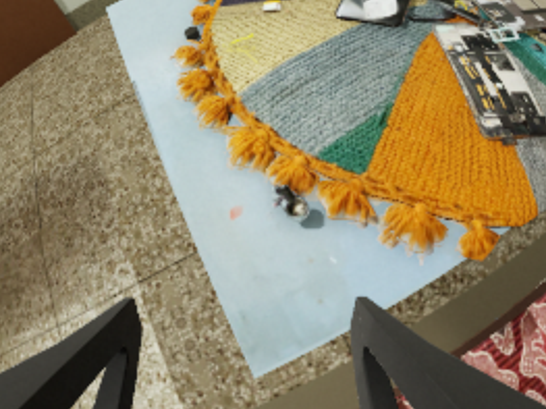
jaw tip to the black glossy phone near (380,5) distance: 35.4 cm.
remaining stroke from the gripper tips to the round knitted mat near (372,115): 20.5 cm.
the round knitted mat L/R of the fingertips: Right.
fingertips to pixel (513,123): Right: 20.9 cm; up: 2.9 cm; forward: 17.0 cm.
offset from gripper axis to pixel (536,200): Right: 21.1 cm; down: 1.6 cm.
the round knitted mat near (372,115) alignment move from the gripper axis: Right: 9.7 cm; up: 1.5 cm.
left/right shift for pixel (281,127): Right: 2.5 cm.
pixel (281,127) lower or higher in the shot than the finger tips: Higher.
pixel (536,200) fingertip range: 24.4 cm.
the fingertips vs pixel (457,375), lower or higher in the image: Higher.
